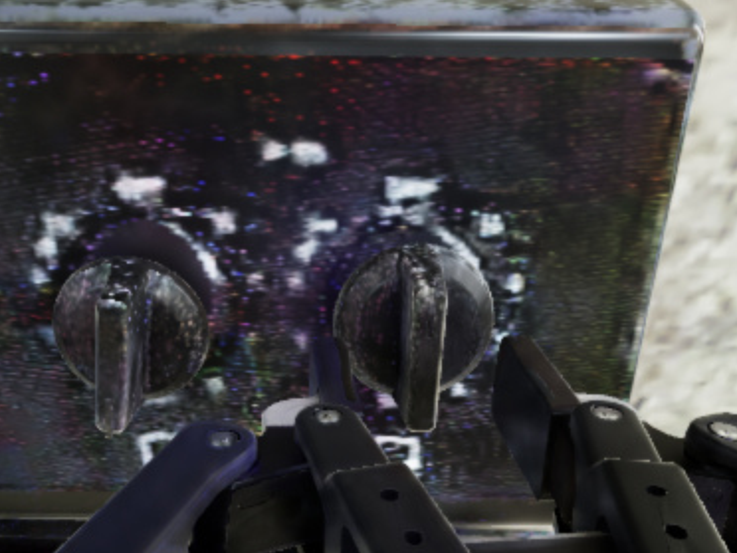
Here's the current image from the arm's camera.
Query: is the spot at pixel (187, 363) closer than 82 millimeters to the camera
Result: Nope.
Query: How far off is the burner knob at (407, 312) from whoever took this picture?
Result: 176 millimeters.
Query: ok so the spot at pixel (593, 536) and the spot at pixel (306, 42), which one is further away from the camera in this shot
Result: The spot at pixel (306, 42).
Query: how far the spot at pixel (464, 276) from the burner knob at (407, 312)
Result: 19 millimeters.
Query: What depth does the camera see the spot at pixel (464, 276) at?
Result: 183 millimeters.
